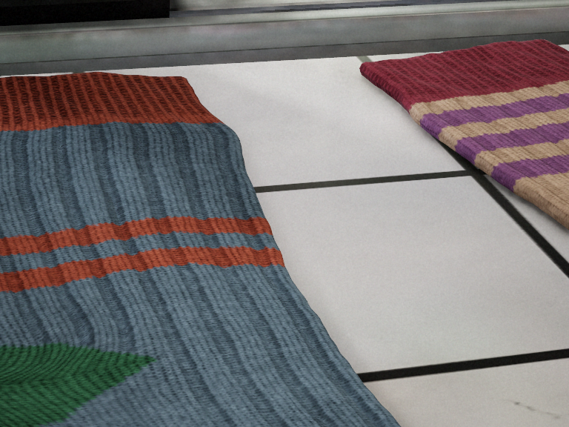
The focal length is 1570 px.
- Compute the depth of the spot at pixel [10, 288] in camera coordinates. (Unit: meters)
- 0.375 metres.
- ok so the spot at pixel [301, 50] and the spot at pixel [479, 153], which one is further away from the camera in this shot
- The spot at pixel [301, 50].
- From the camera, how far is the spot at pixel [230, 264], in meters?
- 0.391 metres.
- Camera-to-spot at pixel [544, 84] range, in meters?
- 0.517 metres.
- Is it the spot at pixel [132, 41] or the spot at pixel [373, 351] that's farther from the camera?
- The spot at pixel [132, 41].
